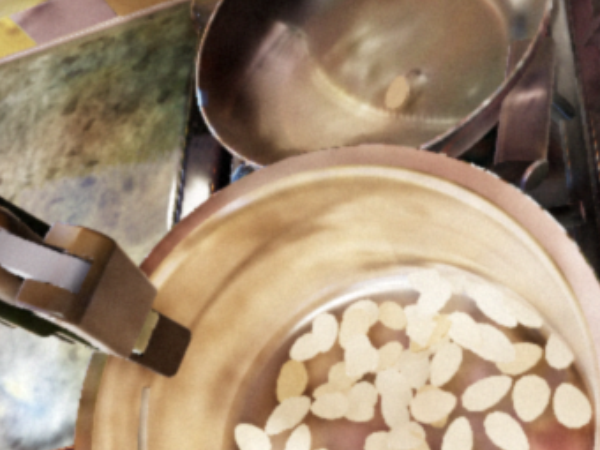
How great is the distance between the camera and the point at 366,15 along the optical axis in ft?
1.568

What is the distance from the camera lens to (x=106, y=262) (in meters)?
0.199

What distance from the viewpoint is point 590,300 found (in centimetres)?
21.0

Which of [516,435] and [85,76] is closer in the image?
[516,435]

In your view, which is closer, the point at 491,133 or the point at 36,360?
the point at 491,133

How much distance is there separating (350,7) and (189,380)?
285 millimetres

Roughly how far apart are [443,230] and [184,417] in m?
0.138

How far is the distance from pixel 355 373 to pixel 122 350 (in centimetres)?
12.5

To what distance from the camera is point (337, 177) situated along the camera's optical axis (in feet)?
0.898

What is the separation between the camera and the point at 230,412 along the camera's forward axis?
1.125 ft

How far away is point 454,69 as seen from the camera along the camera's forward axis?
1.410 feet

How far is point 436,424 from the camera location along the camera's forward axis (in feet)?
0.994

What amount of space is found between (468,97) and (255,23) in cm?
15.4

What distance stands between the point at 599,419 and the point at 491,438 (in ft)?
0.317

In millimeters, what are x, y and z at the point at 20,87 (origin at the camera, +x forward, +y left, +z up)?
(700, 278, 137)

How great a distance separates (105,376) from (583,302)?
169mm

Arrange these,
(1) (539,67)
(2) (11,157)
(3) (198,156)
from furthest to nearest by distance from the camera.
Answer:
1. (2) (11,157)
2. (3) (198,156)
3. (1) (539,67)

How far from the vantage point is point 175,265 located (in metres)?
0.286

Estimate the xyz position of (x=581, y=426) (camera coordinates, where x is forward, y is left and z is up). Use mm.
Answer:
(279, -106, -77)

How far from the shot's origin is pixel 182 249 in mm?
285

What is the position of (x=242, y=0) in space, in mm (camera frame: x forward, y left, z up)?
(474, 38, 145)

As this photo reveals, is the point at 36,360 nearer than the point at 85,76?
Yes

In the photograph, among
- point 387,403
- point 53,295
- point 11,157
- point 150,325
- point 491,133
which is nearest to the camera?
point 53,295
